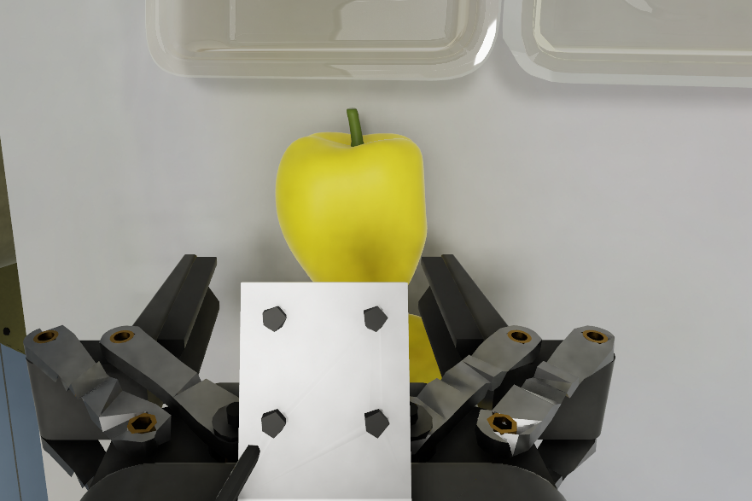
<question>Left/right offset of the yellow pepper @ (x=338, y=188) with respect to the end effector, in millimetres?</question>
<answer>8 millimeters to the right</answer>
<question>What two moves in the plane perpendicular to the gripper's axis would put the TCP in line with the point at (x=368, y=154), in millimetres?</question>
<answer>21 millimeters to the right, then 39 millimeters up</answer>
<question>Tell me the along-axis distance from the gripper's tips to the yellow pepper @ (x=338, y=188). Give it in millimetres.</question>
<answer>25 millimeters</answer>
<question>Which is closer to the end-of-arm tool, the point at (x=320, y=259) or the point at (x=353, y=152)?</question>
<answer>the point at (x=320, y=259)</answer>
